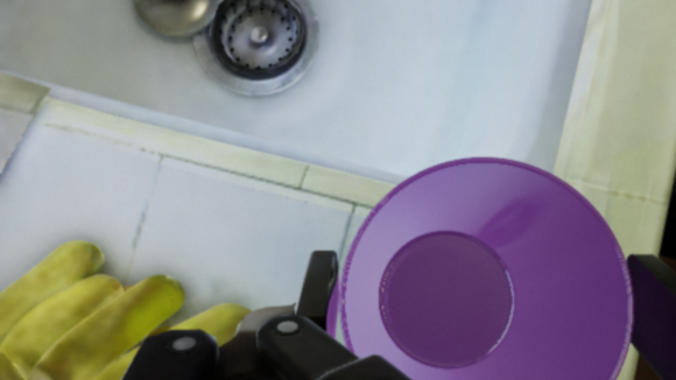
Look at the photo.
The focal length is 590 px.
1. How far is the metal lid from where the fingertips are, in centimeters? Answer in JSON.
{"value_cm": 44}
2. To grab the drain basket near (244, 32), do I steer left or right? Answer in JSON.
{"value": "left"}
